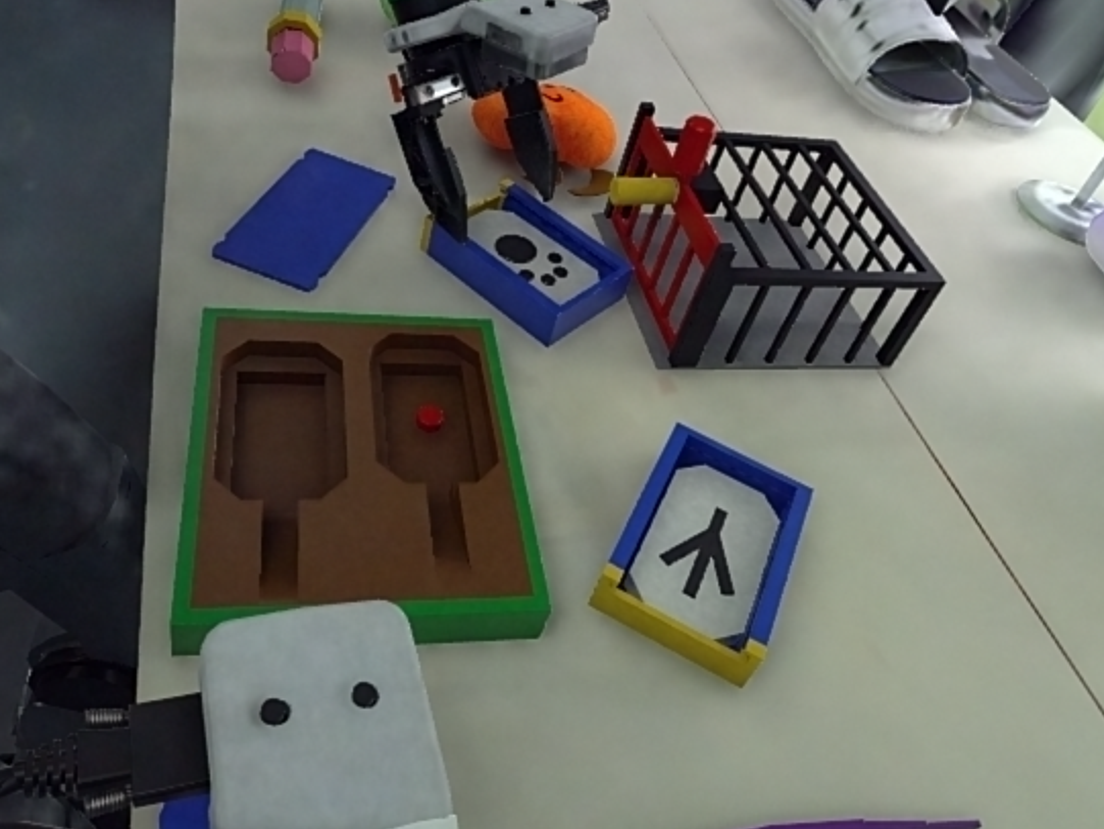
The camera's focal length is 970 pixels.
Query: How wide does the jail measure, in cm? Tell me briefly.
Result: The jail: about 20.5 centimetres.
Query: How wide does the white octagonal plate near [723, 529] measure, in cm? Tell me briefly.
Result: The white octagonal plate near [723, 529]: about 5.2 centimetres.
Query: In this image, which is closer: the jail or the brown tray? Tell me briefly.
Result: The brown tray is the nearer one.
